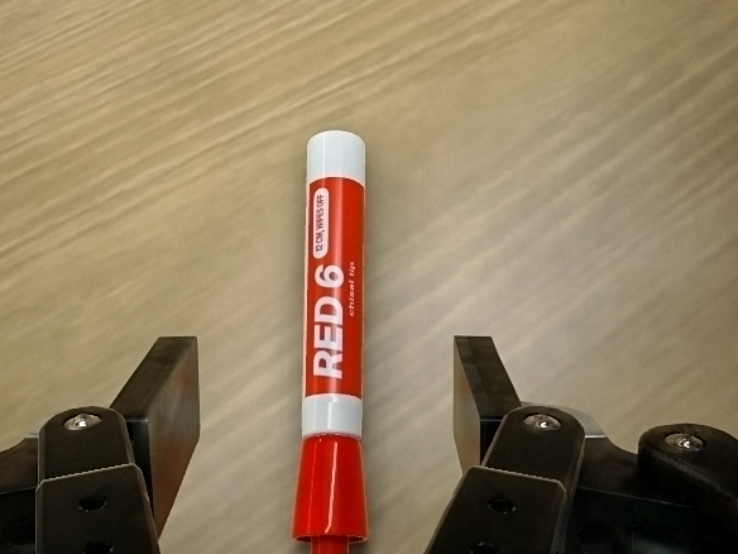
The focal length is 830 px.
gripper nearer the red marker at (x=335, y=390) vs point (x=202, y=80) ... red marker at (x=335, y=390)
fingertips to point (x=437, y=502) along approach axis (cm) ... 4.2
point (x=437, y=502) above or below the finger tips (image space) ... below
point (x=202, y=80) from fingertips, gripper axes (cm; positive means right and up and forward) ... [-4.7, 5.4, 12.9]
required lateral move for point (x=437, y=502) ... right
